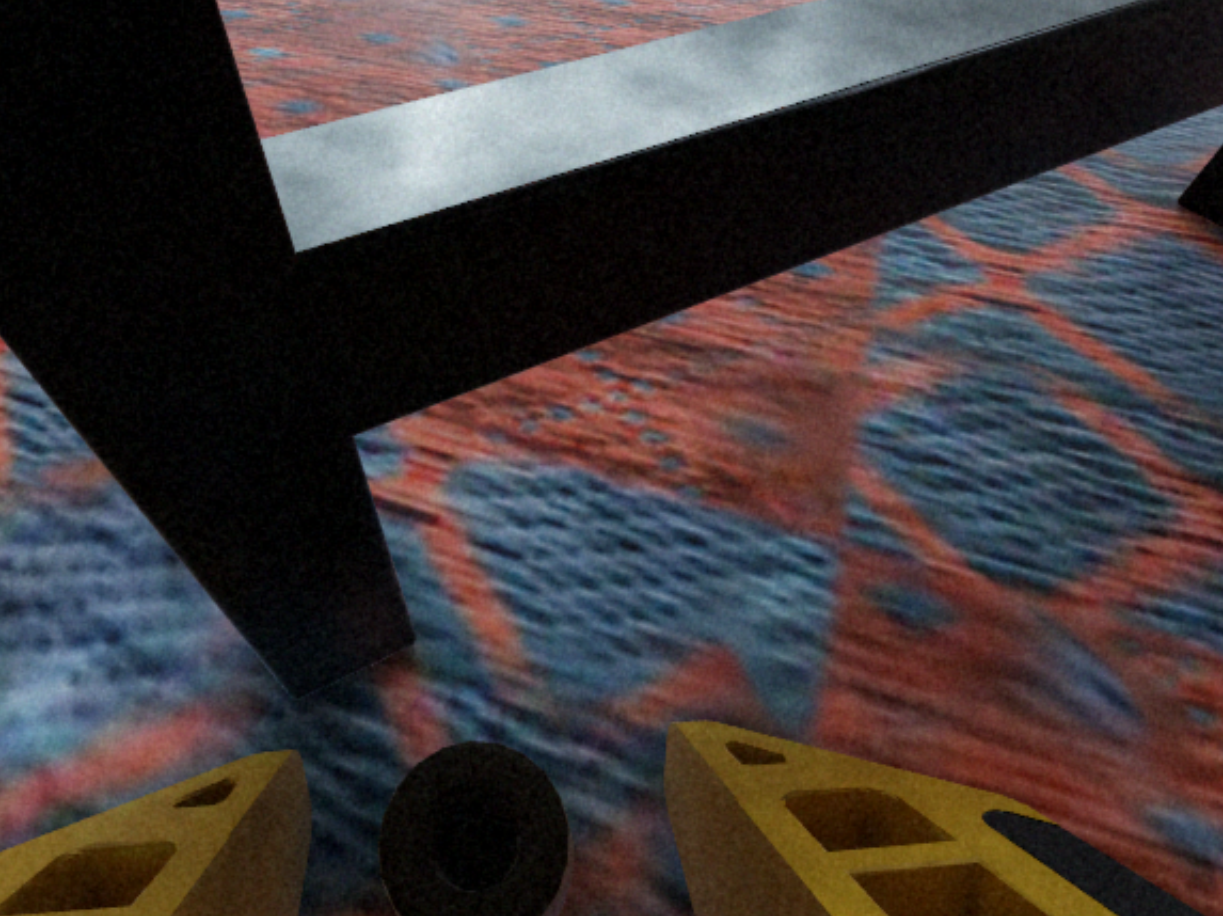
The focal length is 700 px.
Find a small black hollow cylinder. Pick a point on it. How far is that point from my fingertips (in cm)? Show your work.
Where the fingertips would meet: pixel (484, 767), depth ≈ 9.1 cm
Small black hollow cylinder: pixel (436, 846), depth ≈ 8.9 cm
Ahead = object depth - fingertip depth = 8.9 - 9.1 = -0.2 cm
Right of the fingertips ≈ -0.6 cm
Down from the fingertips ≈ 1.0 cm
Total distance = √(ahead² + right² + down²) = √((-0.2)² + (-0.6)² + 1.0²) = 1.2 cm
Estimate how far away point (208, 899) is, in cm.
6.1
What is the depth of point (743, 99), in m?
0.069
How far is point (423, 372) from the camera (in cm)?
6.9
